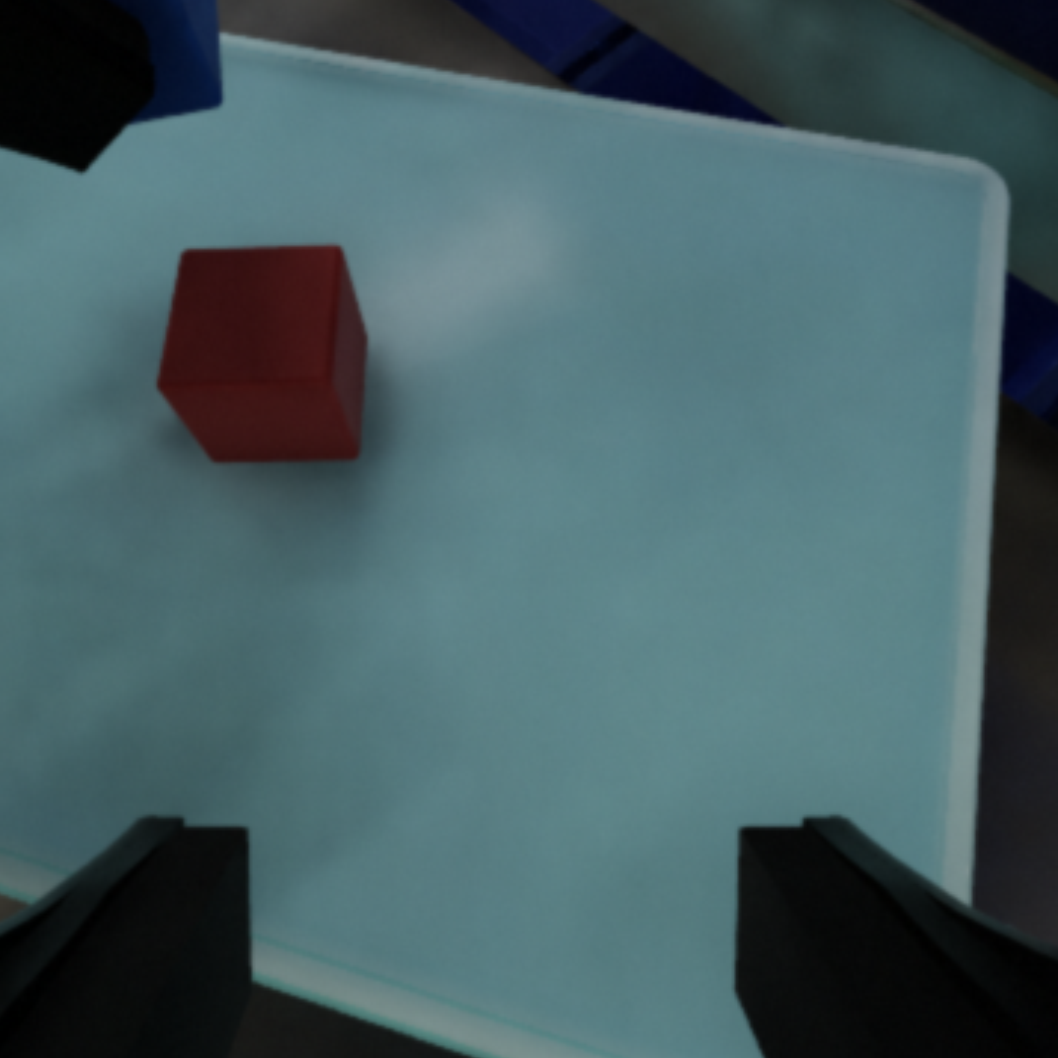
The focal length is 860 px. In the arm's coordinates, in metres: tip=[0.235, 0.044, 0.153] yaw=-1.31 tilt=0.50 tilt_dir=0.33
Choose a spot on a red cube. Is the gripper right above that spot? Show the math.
Red cube: pixel (265, 315)
Going straight down, the gripper lands at: (496, 860)
Offset right in the picture ≈ -0.043 m
Offset up in the picture ≈ 0.098 m
Picture right, in the arm's axes = (cos(yaw), sin(yaw)) = (cos(-1.31), sin(-1.31)) = (0.258, -0.966)
Picture up, in the arm's axes = (-sin(yaw), cos(yaw)) = (0.966, 0.258)
Move = offset right × picture right + offset up × picture up = -0.043 × (0.258, -0.966) + 0.098 × (0.966, 0.258) = (0.084, 0.067) m
New position = tip + move = (0.235, 0.044) + (0.084, 0.067) = (0.319, 0.111) m
Length of the move = √(0.084² + 0.067²) = 0.107 m
Lined up (within 0.02 m)? 0.107 ≥ 0.02, so no
